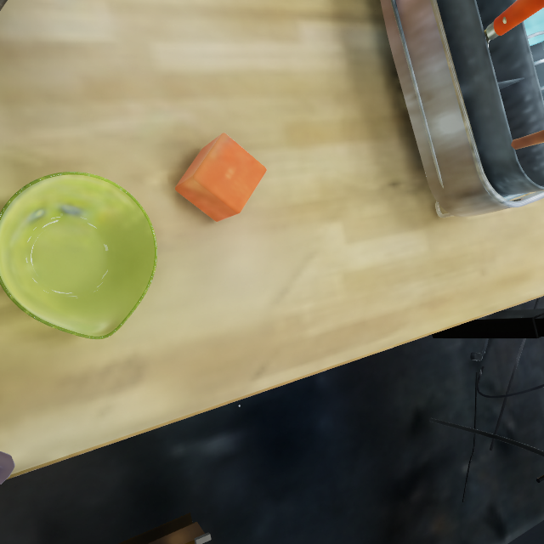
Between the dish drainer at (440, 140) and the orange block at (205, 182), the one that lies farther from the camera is the dish drainer.
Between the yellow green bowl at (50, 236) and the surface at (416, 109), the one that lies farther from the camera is the surface at (416, 109).
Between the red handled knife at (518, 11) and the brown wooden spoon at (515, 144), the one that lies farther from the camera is the brown wooden spoon.
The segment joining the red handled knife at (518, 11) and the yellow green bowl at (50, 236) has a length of 39.9 cm.
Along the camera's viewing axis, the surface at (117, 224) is 44.0 cm out.
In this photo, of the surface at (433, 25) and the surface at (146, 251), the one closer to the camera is the surface at (146, 251).
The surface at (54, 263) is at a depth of 42.9 cm.
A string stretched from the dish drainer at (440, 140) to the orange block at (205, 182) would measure 24.1 cm.
